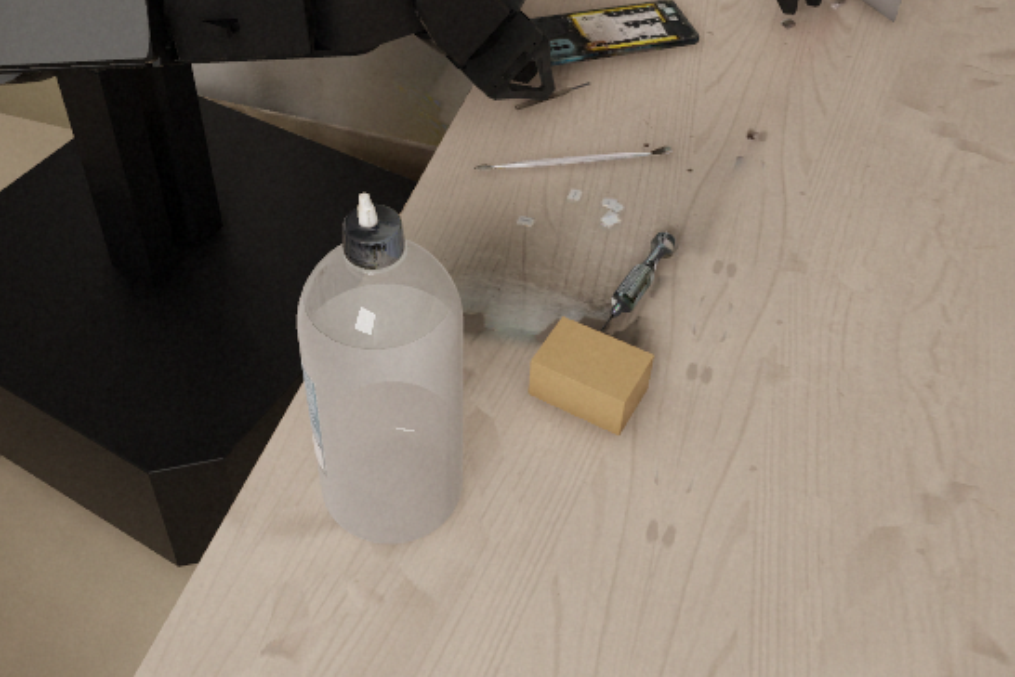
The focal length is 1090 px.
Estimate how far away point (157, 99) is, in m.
1.394
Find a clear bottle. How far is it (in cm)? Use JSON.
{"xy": [411, 363], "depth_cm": 54.0}
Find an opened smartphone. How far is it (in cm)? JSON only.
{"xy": [588, 45], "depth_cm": 101.7}
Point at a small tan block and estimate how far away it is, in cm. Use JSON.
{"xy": [592, 367], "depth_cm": 69.8}
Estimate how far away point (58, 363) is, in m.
1.400
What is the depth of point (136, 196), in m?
1.395
